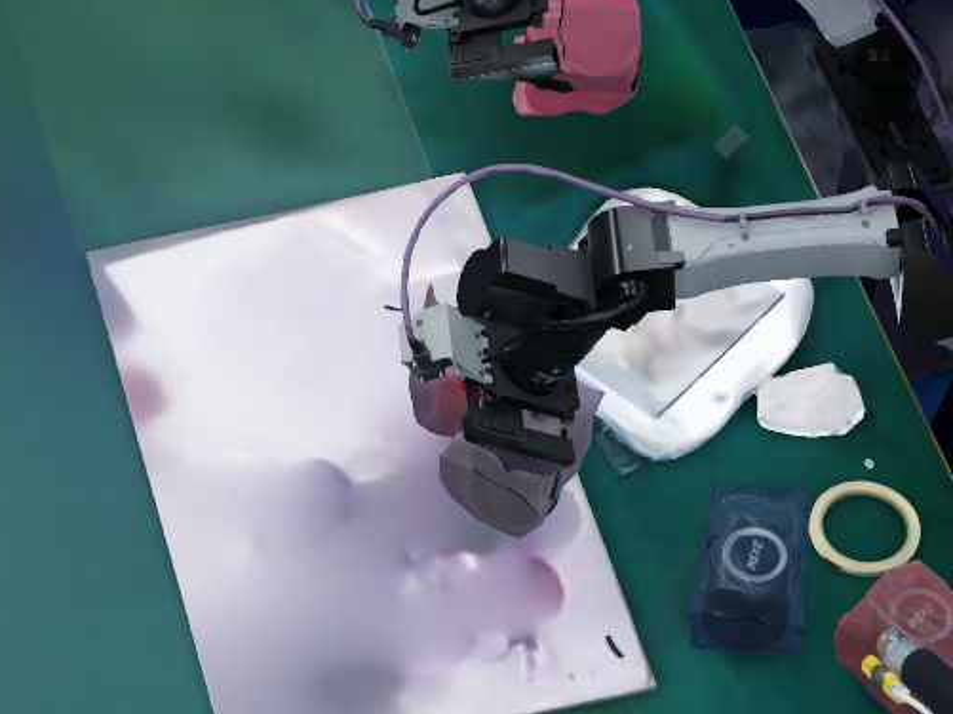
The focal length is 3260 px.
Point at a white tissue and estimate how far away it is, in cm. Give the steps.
Location: (822, 402)
Edges: (757, 399), (861, 399)
Size in the image = 861 - 757 = 104 px
Actual size ≈ 9.4 cm
Distance = focal length * actual size / size in the image = 3260 * 9.4 / 104 = 294.7 cm
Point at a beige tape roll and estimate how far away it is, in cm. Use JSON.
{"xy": [908, 553], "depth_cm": 288.6}
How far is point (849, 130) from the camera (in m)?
3.165
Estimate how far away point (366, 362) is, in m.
3.014
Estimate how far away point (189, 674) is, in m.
2.823
